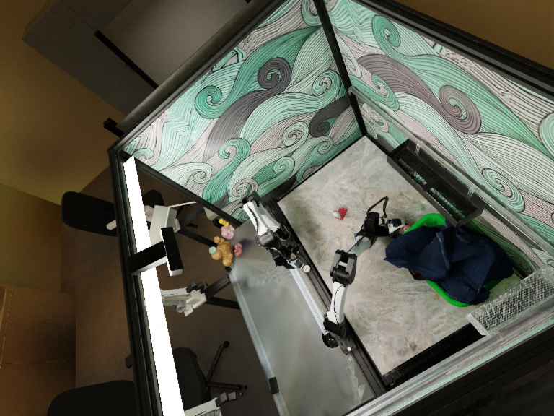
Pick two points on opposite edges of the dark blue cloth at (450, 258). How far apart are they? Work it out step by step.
Physical size ≈ 25.7 cm
Edges: (437, 283), (468, 227)
Apparent size = √((468 - 437)² + (283 - 227)²) = 64 px
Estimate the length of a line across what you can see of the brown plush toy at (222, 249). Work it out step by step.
Physical size ≈ 14.0 cm
Edges: (217, 259), (228, 241)
Apparent size = √((228 - 217)² + (259 - 241)²) = 21 px
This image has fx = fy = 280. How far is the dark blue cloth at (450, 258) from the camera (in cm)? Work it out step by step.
Depth = focal length · physical size / apparent size = 280 · 25.7 / 64 = 112.4 cm
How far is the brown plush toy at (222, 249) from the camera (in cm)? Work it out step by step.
Depth = focal length · physical size / apparent size = 280 · 14.0 / 21 = 186.7 cm
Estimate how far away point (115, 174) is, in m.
1.086
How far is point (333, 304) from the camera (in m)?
1.239
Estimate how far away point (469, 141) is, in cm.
88.2
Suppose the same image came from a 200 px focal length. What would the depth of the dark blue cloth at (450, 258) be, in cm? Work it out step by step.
Depth = focal length · physical size / apparent size = 200 · 25.7 / 64 = 80.3 cm
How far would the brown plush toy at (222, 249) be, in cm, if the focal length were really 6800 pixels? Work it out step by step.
Depth = focal length · physical size / apparent size = 6800 · 14.0 / 21 = 4533.3 cm
